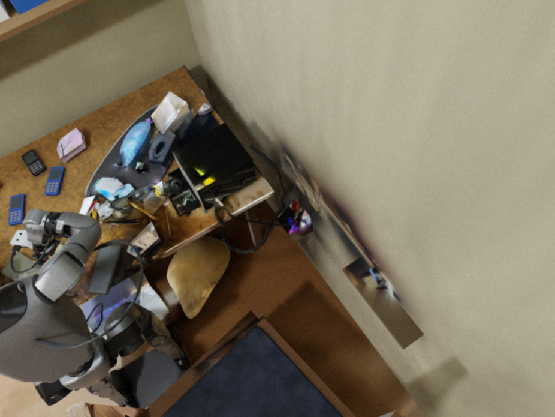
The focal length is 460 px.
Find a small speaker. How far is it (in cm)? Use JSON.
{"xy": [165, 148], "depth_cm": 156.4}
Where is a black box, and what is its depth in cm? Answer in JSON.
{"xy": [207, 158], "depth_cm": 141.5}
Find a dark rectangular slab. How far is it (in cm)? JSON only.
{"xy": [97, 281], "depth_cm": 139.0}
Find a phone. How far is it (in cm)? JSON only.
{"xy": [35, 163], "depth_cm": 163.5}
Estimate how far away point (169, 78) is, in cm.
178.0
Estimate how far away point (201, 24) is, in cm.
162.0
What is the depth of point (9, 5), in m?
1.245
